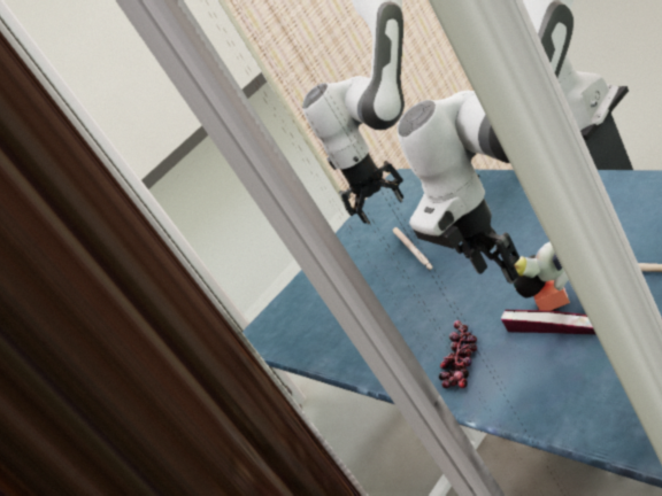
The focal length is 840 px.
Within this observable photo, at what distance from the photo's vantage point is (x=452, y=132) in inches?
50.35

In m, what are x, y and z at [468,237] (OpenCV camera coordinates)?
(0.231, -0.018, 1.401)

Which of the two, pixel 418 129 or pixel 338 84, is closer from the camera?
pixel 418 129

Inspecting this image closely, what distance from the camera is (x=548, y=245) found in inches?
59.46

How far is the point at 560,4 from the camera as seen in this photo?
126.0 centimetres

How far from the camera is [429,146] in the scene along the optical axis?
49.71 inches

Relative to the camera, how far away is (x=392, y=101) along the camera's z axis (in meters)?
1.74

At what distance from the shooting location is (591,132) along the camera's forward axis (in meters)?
2.01

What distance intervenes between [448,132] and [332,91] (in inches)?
22.41

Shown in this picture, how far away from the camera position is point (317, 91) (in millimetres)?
1790

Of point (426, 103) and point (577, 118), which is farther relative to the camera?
point (577, 118)

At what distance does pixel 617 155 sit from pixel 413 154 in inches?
40.74

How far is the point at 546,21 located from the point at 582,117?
82.2 centimetres

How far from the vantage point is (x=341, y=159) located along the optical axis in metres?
1.84

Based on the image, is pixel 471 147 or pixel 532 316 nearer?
pixel 471 147

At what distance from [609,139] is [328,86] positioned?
30.40 inches

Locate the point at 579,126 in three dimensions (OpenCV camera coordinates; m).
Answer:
(0.608, -0.296, 2.028)
